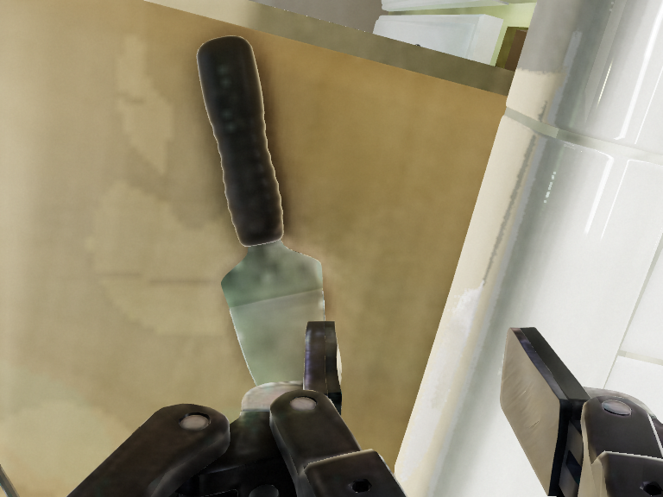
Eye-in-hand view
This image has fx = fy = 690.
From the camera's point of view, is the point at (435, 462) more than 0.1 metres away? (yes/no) yes
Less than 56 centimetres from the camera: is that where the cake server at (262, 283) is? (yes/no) yes
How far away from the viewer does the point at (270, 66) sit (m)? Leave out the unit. 0.363
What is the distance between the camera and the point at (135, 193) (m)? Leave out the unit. 0.382
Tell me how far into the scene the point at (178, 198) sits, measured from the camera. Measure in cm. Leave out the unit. 38.4
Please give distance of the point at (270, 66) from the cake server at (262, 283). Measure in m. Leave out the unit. 0.120
